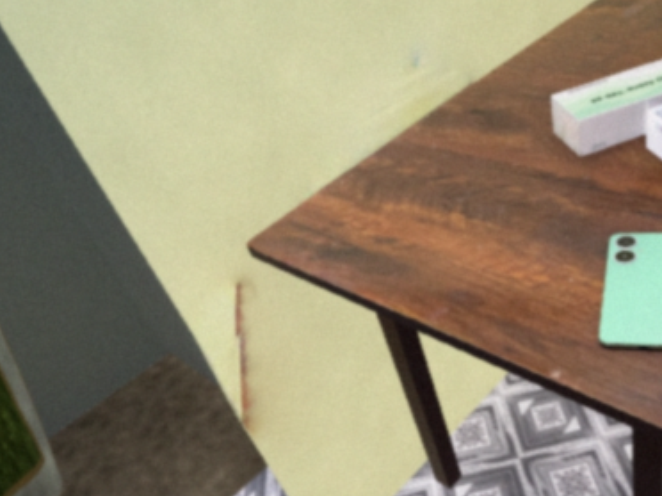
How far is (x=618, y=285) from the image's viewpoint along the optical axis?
22.14 inches

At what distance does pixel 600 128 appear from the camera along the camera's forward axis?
0.77 meters

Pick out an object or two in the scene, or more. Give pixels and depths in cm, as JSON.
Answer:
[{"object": "mint green smartphone", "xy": [637, 319], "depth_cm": 51.9}]

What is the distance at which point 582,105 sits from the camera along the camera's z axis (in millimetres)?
786

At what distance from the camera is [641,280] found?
557mm

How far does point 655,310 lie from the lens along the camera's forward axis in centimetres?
52.0

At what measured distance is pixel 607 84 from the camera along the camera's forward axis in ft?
2.66

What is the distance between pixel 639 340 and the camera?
0.50 meters

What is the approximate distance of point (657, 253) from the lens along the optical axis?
579 mm
